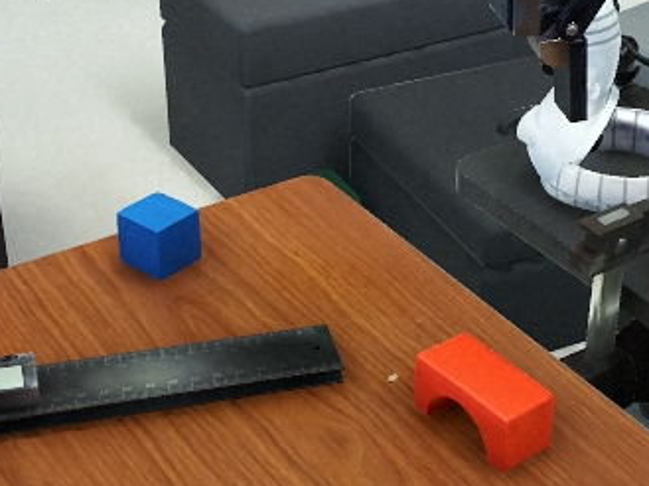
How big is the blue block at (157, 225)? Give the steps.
Physical span ≈ 4.6 cm
Edge pixels: (155, 193), (163, 280)
Span in the image = sqrt((163 - 155)^2 + (280 - 193)^2) = 87 px
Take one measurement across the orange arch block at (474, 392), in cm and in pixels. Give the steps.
Physical span ≈ 6.8 cm
Edge pixels: (422, 352), (545, 448)
Span in the image = sqrt((545 - 422)^2 + (448 - 352)^2) = 156 px
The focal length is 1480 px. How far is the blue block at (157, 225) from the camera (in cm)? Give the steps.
Distance from the camera = focal length * physical span / span in the image = 1480 * 4.6 / 87 = 78.3 cm
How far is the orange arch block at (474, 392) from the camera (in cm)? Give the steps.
Distance from the camera = focal length * physical span / span in the image = 1480 * 6.8 / 156 = 64.5 cm
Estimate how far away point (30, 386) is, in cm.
63.3
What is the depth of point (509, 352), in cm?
70.4
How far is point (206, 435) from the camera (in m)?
0.64
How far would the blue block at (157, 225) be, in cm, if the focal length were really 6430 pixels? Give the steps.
Distance from the camera = focal length * physical span / span in the image = 6430 * 4.6 / 87 = 340.0 cm
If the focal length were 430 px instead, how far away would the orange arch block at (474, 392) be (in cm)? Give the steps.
Distance from the camera = focal length * physical span / span in the image = 430 * 6.8 / 156 = 18.7 cm
